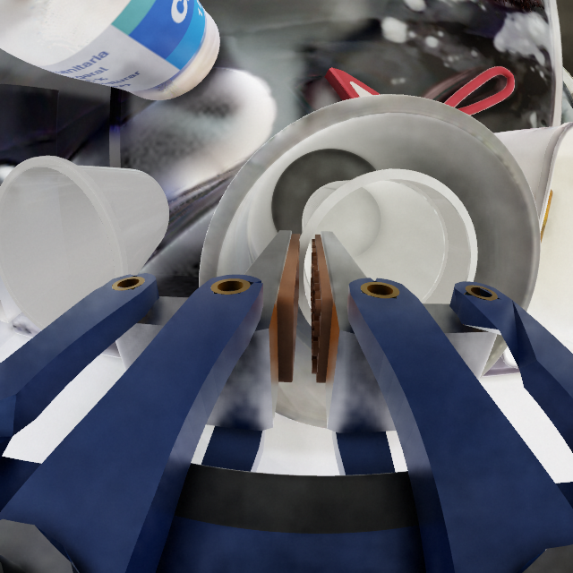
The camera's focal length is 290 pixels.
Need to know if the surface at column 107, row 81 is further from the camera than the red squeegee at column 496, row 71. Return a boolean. false
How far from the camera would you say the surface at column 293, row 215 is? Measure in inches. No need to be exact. It's about 9 inches away.
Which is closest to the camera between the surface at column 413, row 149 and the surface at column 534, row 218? The surface at column 534, row 218, by the look of it.
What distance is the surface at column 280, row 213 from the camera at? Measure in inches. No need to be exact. That's 9 inches.
